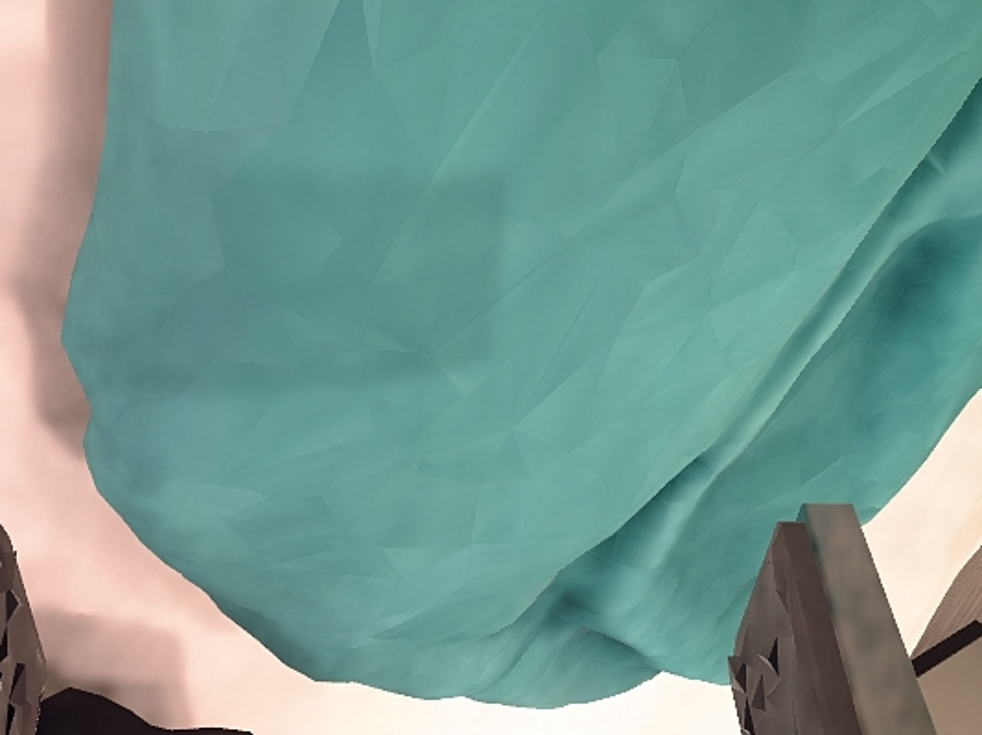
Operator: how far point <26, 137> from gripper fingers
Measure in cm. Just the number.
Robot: 4.9
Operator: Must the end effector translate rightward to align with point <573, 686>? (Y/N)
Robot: Y
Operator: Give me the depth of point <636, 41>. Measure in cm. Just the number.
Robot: 12.3
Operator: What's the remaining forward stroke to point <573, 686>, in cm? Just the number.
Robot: 6.7
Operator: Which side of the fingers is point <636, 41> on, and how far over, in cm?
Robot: right: 2.2
